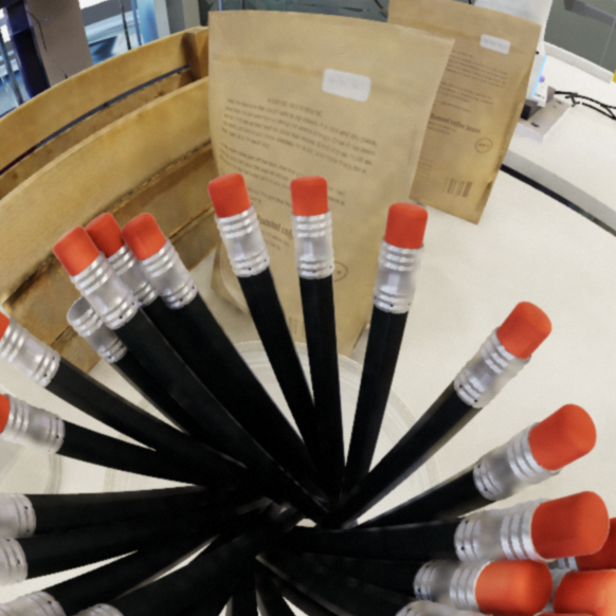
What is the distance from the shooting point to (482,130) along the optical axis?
278 mm

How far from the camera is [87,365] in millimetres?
241

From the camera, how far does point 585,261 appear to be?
304 mm

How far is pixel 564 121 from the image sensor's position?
499mm

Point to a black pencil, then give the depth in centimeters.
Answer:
(0, 519), 3.7 centimeters

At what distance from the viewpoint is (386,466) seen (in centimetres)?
7.9

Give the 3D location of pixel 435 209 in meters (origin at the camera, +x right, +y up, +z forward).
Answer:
(0.123, 0.098, 0.346)

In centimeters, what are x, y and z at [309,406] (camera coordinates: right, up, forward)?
(0.0, -2.7, 10.0)

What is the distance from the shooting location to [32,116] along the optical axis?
276 millimetres

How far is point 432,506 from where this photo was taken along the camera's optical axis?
0.059 m

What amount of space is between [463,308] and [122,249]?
25.7 cm

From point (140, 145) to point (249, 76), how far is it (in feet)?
0.271

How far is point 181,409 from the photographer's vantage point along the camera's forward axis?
8.7 cm

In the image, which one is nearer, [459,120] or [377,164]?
[377,164]

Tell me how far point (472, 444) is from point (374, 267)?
0.411 feet

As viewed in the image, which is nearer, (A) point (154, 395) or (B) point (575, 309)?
(A) point (154, 395)

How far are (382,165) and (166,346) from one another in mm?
120

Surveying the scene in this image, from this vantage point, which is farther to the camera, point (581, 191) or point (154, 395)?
point (581, 191)
